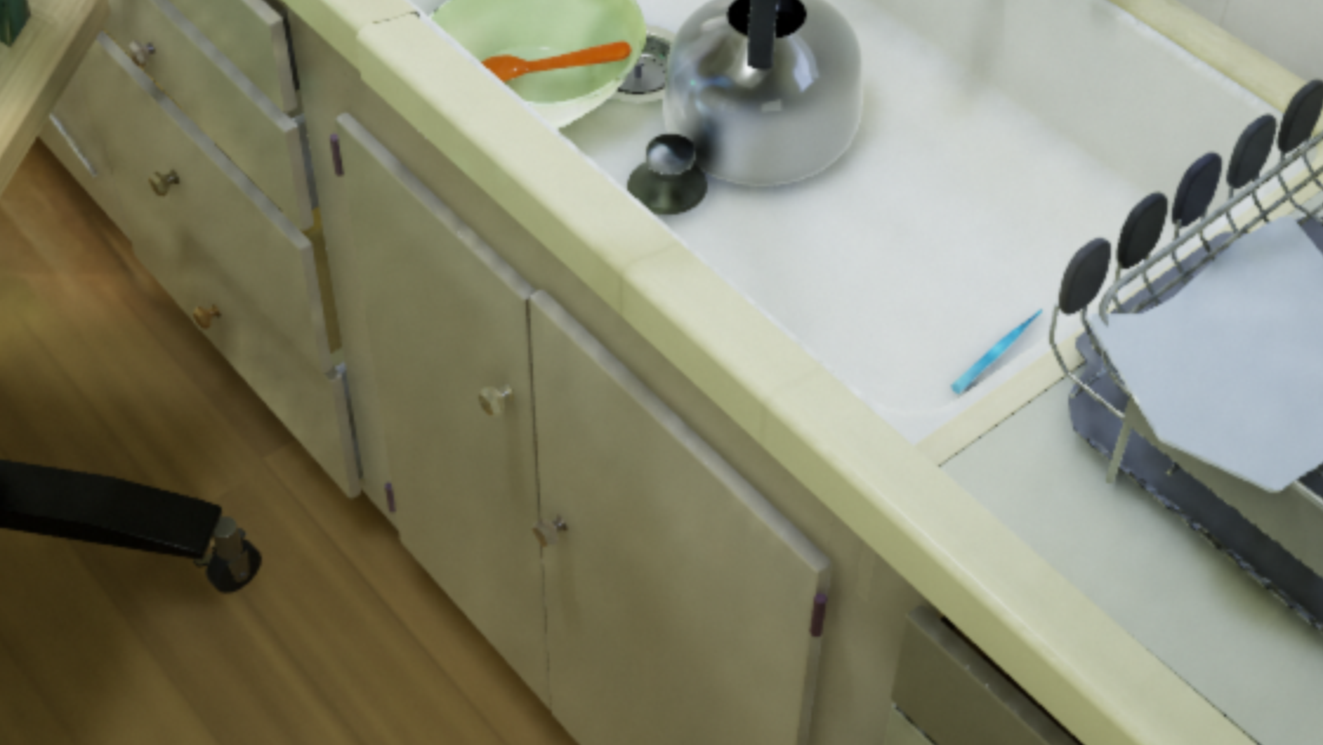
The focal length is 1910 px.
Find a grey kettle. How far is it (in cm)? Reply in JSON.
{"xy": [784, 57], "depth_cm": 165.5}
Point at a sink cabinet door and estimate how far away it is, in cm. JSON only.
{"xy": [661, 621], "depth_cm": 167.6}
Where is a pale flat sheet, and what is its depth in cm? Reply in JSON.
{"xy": [1258, 411], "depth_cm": 115.7}
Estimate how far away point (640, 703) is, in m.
1.821
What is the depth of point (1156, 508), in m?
1.258
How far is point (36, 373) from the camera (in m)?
2.515
